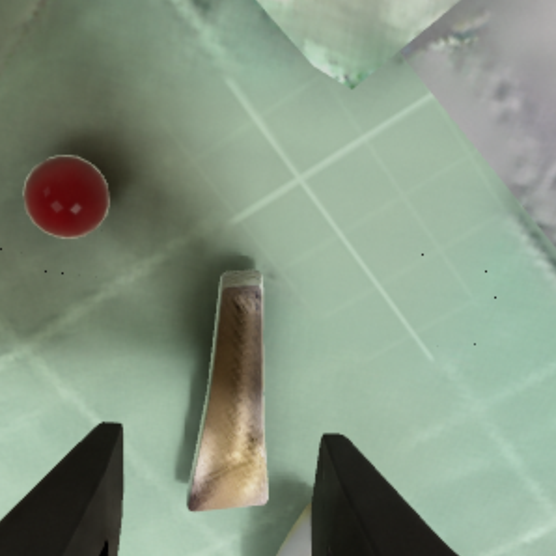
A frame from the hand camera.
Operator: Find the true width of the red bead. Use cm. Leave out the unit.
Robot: 1.1
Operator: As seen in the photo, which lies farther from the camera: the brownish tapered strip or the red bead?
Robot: brownish tapered strip
